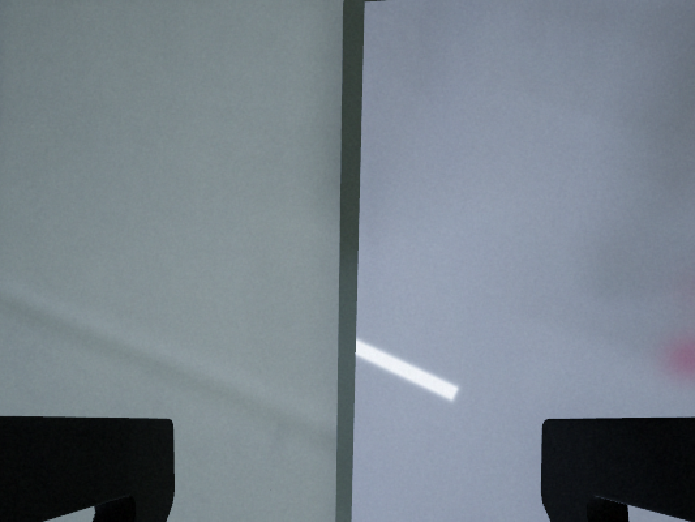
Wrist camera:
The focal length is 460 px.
- dist the spot at (642,513) to the spot at (655,303) (inches)?
- 2.3 inches
- the camera and the spot at (384,158) less than 10 inches apart? (yes/no)
- Yes
- Can you tell how much farther the camera is from the spot at (424,435) than from the spot at (655,303) (inches)?
- 1.0 inches
